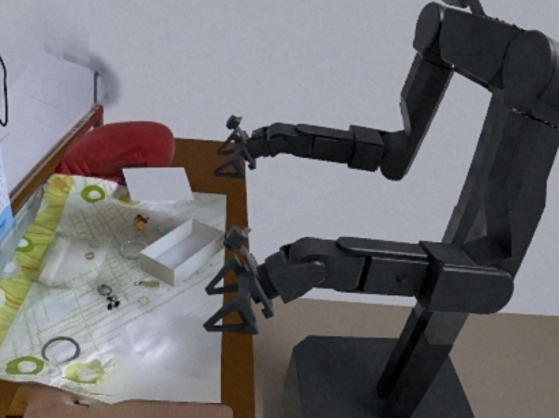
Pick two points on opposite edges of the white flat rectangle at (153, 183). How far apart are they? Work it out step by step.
Physical size ≈ 17.2 cm
Edges: (126, 184), (189, 183)
Size in the image = √((189 - 126)² + (184 - 183)²) = 63 px
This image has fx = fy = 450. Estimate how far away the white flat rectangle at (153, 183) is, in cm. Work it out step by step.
Depth = focal length · physical size / size in the image = 450 · 17.2 / 63 = 122.9 cm
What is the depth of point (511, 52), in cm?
56.0
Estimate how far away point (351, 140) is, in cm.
107.4
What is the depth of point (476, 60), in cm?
67.5
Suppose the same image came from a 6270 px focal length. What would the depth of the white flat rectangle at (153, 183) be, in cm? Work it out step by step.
Depth = focal length · physical size / size in the image = 6270 · 17.2 / 63 = 1711.8 cm
